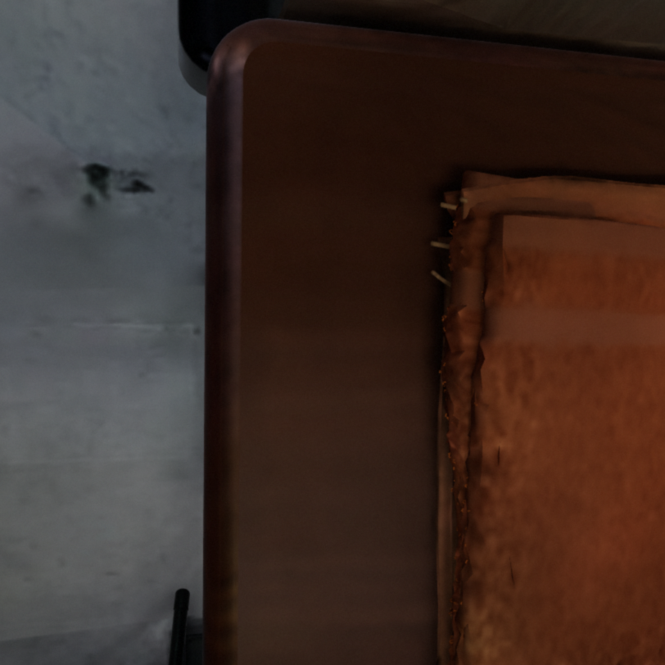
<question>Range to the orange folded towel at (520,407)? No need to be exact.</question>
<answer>22 centimeters.</answer>
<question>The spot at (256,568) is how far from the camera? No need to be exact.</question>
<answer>23 centimeters.</answer>
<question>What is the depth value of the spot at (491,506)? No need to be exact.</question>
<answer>22 centimeters.</answer>
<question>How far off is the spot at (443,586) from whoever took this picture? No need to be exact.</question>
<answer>24 centimeters.</answer>
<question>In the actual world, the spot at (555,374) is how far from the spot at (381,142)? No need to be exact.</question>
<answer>8 centimeters.</answer>
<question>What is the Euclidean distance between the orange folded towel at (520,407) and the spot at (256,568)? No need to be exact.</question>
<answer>9 centimeters.</answer>
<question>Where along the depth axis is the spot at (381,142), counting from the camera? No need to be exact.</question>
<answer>23 centimeters.</answer>
